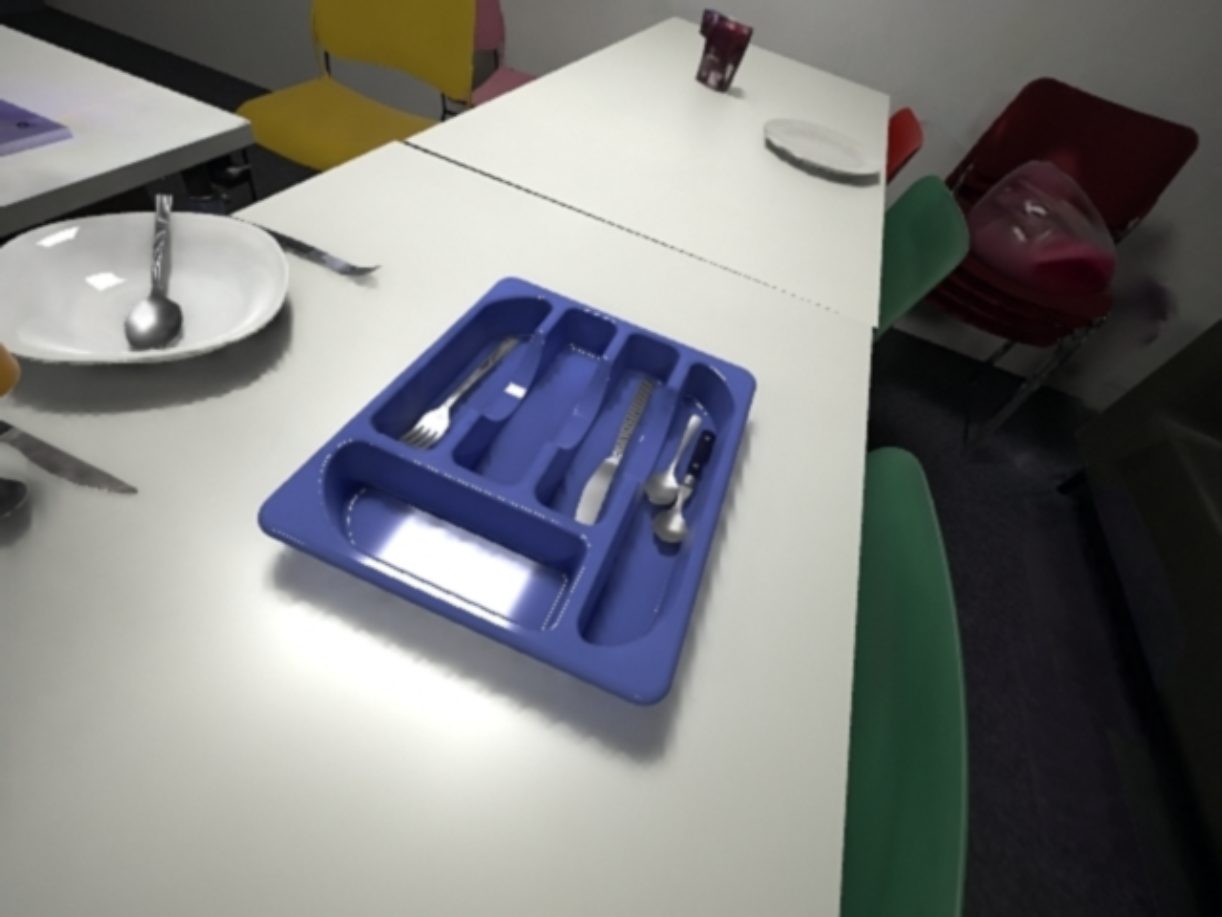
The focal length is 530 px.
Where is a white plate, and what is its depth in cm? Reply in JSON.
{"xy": [816, 142], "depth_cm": 118.3}
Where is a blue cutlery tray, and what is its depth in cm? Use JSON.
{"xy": [485, 556], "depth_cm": 39.5}
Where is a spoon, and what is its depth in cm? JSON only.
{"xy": [674, 522], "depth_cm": 44.6}
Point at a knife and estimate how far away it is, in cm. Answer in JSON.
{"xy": [596, 493], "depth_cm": 44.7}
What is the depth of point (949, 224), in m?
1.034
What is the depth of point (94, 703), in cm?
29.3
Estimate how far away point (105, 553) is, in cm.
34.4
